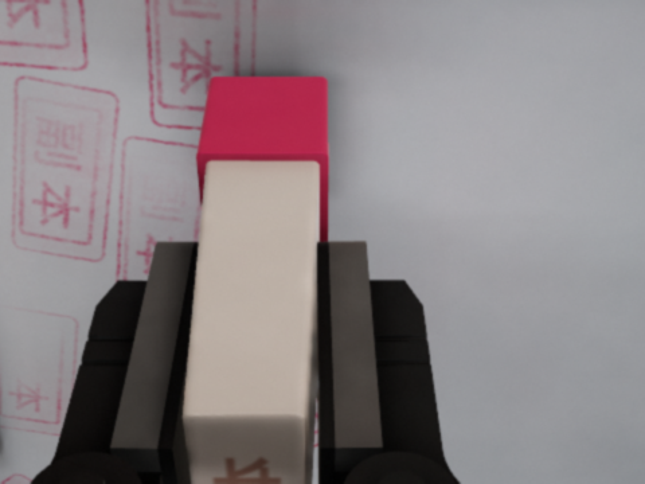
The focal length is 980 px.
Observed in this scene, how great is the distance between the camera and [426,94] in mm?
165

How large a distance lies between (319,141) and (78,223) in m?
0.07

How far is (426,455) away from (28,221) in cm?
10.4

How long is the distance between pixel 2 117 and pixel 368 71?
0.208 ft

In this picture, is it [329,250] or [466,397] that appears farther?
[466,397]

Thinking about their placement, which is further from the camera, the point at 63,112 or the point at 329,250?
the point at 63,112

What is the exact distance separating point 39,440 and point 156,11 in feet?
0.37

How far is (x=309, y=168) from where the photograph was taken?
131 millimetres

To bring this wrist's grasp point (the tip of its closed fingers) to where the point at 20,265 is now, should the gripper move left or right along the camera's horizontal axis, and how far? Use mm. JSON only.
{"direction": "left", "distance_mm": 50}

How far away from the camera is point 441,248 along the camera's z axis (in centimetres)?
18.6

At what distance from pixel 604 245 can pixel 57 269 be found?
4.12 inches

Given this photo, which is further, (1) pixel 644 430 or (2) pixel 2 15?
(1) pixel 644 430

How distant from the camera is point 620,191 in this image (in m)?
0.18

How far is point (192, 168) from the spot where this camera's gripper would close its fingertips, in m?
0.05

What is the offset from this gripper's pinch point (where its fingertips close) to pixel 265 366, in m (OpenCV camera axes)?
(0.002, 0.002, -0.028)

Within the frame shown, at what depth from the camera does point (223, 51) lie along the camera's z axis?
0.526 feet

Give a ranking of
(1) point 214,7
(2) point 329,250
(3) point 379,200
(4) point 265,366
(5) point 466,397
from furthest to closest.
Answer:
(5) point 466,397, (3) point 379,200, (1) point 214,7, (2) point 329,250, (4) point 265,366

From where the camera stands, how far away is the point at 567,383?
209 millimetres

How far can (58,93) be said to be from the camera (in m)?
0.17

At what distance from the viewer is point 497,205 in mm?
179

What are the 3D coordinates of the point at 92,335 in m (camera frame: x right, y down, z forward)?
(-0.029, 0.012, 0.122)

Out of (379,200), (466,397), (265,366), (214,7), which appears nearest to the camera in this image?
(265,366)

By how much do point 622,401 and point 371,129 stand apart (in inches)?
3.50

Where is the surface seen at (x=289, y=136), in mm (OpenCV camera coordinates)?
(-5, -14, 135)

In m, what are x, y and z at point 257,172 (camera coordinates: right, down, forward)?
(-0.009, -0.009, 0.131)

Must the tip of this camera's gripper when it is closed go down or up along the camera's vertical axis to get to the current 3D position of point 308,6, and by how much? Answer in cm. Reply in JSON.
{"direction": "up", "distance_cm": 4.8}

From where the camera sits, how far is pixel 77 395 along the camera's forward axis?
0.375 ft
